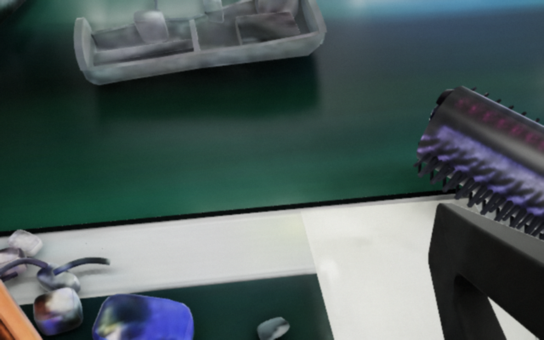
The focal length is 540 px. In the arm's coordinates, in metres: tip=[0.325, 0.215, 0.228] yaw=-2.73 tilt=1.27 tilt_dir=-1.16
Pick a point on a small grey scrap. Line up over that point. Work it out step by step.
Small grey scrap: pixel (268, 331)
Where the gripper would land: below the picture
Gap right in the picture ≈ 0.012 m
Gap up in the picture ≈ 0.072 m
Picture right, in the arm's axes = (cos(yaw), sin(yaw)) = (cos(-2.73), sin(-2.73)) = (-0.916, -0.400)
Picture up, in the arm's axes = (-sin(yaw), cos(yaw)) = (0.400, -0.916)
Move = gap right × picture right + gap up × picture up = 0.012 × (-0.916, -0.400) + 0.072 × (0.400, -0.916) = (0.018, -0.071) m
New position = tip + move = (0.325, 0.215) + (0.018, -0.071) = (0.343, 0.144) m
Distance to move = √(0.018² + (-0.071)²) = 0.073 m
Lined up already (within 0.02 m)? 0.073 ≥ 0.02, so no
